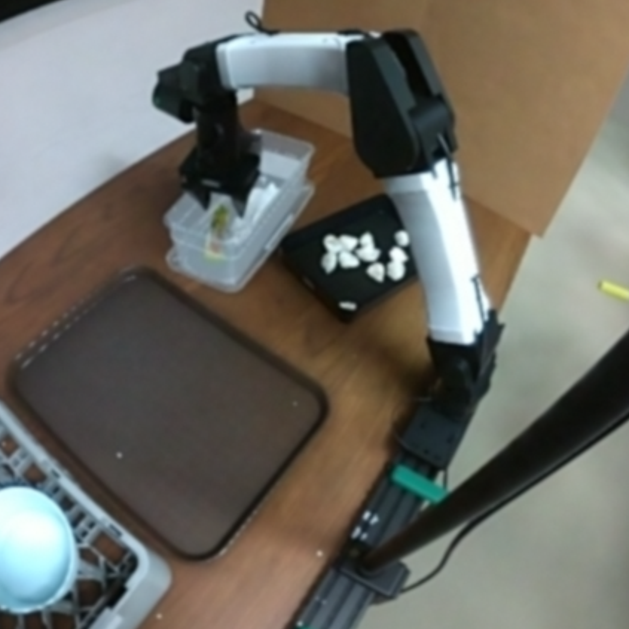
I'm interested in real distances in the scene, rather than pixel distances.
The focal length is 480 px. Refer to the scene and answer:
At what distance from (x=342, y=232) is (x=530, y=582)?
1150 mm

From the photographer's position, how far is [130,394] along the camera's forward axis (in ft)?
1.99

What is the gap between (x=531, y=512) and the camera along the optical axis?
4.263 ft

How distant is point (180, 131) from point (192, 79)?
0.58m

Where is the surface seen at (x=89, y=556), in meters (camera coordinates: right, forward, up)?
(-0.271, 0.469, -0.281)

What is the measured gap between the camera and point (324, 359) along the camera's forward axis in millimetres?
683

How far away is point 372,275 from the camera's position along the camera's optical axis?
0.79 m

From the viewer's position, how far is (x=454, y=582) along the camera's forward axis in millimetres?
1154

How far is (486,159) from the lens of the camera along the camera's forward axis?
2.978 ft

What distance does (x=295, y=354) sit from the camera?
2.239 feet

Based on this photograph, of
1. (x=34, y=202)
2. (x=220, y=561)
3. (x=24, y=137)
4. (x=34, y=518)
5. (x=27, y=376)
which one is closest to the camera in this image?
(x=34, y=518)

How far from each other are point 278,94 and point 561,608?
166.0 cm

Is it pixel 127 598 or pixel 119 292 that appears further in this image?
pixel 119 292

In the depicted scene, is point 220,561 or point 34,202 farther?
point 34,202

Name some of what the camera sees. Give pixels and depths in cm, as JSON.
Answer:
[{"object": "brown serving tray", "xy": [127, 427], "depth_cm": 57.6}, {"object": "light blue bowl", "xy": [11, 536], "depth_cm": 38.3}, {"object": "black tray", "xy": [302, 255], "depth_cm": 80.6}, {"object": "grey dish rack", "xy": [140, 604], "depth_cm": 40.8}]

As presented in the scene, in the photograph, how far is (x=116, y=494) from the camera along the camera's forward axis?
519mm

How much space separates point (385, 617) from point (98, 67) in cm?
141.7

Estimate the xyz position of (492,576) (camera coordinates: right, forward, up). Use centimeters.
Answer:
(50.2, 116.7, -76.5)
